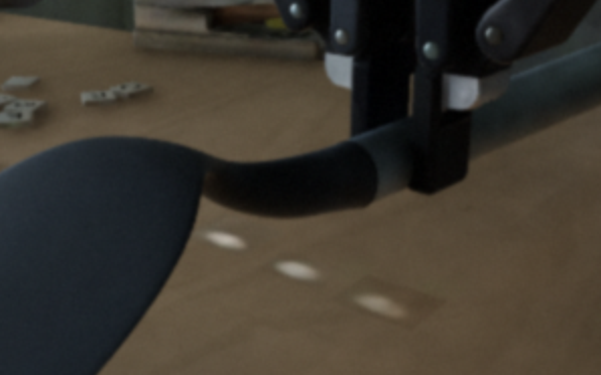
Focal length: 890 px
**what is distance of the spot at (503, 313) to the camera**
27.9 cm.

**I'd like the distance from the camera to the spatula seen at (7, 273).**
17.9 cm.

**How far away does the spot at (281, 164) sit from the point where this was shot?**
23.8 cm.

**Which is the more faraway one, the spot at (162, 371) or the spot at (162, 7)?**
The spot at (162, 7).

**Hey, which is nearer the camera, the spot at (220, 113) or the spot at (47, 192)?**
The spot at (47, 192).

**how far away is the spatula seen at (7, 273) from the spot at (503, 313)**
15.8 cm.

